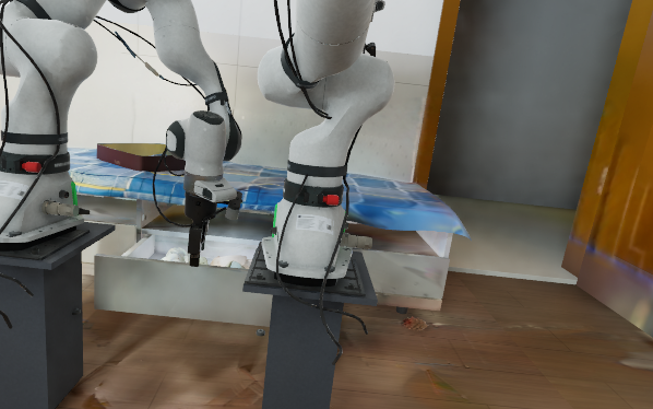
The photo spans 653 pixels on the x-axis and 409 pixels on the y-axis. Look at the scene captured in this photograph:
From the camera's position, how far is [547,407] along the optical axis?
43.67 inches

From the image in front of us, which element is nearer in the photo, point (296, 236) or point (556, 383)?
point (296, 236)

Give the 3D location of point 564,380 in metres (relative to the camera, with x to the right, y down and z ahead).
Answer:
(0.666, 0.495, 1.242)

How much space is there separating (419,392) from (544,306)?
89.7cm

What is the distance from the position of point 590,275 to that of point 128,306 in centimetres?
184.8

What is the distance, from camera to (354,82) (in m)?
0.746

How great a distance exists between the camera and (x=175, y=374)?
1.016m

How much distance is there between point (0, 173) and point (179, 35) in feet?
1.567

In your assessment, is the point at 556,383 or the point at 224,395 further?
the point at 556,383

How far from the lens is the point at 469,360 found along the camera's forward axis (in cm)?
127.2

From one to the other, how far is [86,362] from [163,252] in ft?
1.428

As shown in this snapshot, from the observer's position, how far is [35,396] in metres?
0.810

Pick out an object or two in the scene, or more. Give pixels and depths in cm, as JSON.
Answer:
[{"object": "blue patterned cloth cover", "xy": [392, 213], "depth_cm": 126.0}]

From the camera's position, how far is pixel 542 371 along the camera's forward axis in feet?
4.169

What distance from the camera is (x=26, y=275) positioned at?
0.752 m

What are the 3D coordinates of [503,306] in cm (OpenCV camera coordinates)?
(68.0, 39.4, 168.2)

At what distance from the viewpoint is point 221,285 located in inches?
41.42

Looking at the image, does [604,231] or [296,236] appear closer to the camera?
[296,236]
